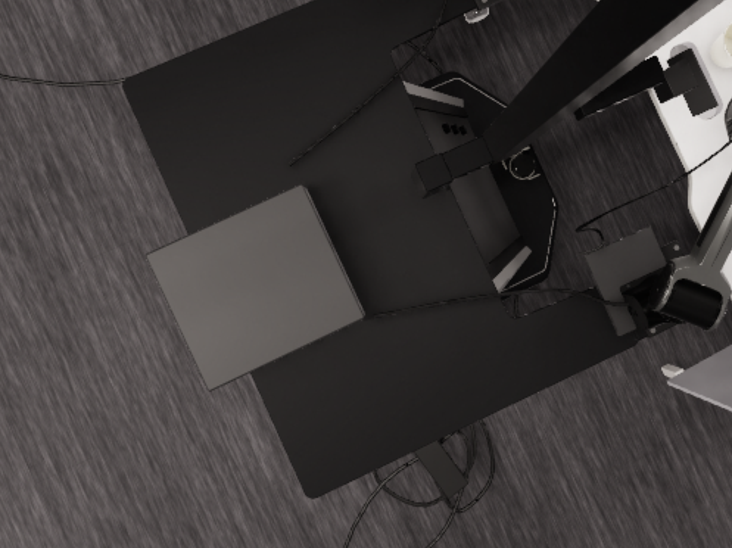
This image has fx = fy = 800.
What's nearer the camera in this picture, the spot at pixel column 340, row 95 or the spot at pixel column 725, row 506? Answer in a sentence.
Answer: The spot at pixel column 340, row 95 sits closer.
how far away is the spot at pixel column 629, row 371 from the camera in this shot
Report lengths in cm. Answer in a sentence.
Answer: The camera is 202 cm from the spot at pixel column 629, row 371.
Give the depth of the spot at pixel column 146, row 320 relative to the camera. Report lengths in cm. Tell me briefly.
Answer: Roughly 203 cm.
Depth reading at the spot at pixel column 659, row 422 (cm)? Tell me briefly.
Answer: Roughly 203 cm.
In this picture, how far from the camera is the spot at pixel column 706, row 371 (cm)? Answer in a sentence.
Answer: I'd estimate 183 cm.
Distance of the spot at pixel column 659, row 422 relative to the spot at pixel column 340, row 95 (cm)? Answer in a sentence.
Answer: It's about 127 cm.
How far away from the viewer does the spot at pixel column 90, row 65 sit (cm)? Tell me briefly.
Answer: Close to 202 cm.
